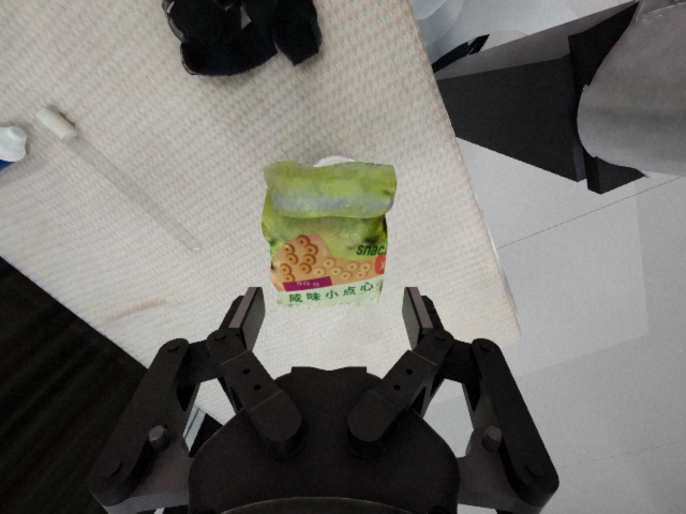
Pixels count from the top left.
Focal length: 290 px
Relative to the jaws, the side-to-side position of the green snack bag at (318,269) is 1.2 centimetres to the left.
The approach depth from the fingertips to the clear test tube at (73,142) is about 18.6 centimetres.
The alignment correction needed for the clear test tube at (73,142) in the gripper frame is 28.5 centimetres to the left and 6.4 centimetres up.
